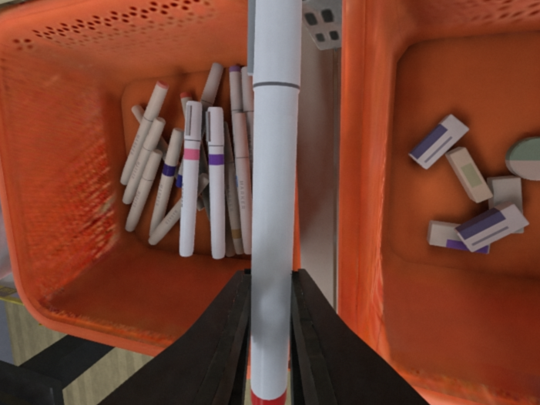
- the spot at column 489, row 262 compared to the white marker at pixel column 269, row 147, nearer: white marker at pixel column 269, row 147
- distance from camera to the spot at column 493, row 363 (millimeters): 156
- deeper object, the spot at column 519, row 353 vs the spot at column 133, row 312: spot at column 133, row 312
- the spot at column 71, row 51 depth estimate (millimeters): 235
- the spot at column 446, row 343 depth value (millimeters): 169
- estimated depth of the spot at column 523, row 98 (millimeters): 172
